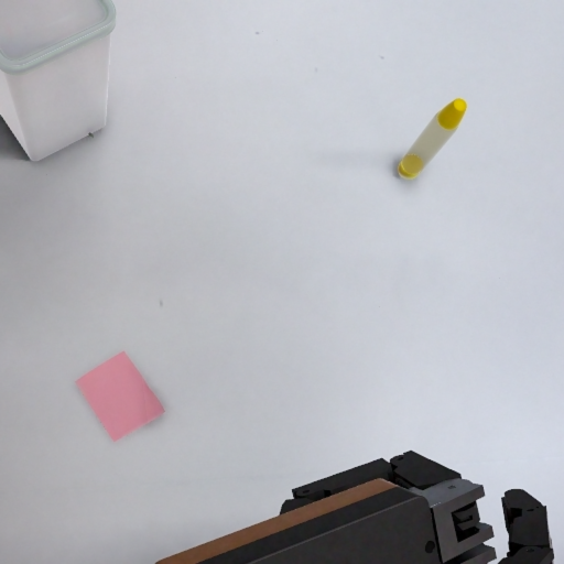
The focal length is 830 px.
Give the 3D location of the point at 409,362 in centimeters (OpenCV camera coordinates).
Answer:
(12.0, 7.6, 78.5)

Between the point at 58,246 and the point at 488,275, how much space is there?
0.41 metres

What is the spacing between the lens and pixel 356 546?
34.4 centimetres

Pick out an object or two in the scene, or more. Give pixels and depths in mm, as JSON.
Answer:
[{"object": "pink card", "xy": [114, 379], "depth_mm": 726}, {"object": "yellow cap", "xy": [449, 117], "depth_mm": 723}, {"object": "translucent glue tube", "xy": [435, 136], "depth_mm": 750}]

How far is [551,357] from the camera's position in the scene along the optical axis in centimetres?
81.5

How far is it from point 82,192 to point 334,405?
0.999 ft

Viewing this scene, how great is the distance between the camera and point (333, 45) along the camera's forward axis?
2.856ft

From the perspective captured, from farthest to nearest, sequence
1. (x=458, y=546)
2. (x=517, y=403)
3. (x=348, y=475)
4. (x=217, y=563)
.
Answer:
1. (x=517, y=403)
2. (x=348, y=475)
3. (x=458, y=546)
4. (x=217, y=563)

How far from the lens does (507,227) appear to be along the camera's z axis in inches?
33.36

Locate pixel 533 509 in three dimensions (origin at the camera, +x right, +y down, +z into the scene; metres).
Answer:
(0.144, 0.130, 0.477)

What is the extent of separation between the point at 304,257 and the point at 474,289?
0.17m

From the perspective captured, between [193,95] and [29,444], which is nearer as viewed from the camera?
[29,444]

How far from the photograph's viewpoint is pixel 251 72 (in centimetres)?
84.3

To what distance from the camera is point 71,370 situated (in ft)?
2.37

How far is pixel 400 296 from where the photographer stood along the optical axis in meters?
0.80

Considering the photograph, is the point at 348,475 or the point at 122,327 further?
the point at 122,327

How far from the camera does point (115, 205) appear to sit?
774 mm

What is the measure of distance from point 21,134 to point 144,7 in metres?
0.21
